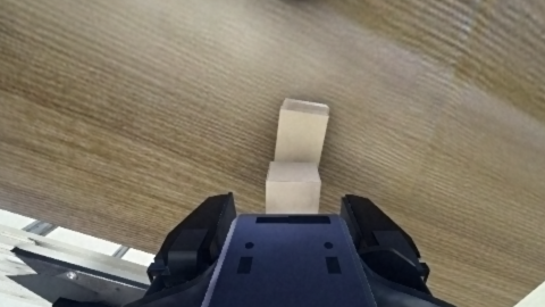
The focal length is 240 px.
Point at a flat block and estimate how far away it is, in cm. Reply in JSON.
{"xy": [292, 137], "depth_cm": 14.9}
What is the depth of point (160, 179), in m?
0.20
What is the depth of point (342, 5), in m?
0.14
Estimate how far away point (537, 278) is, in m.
0.24
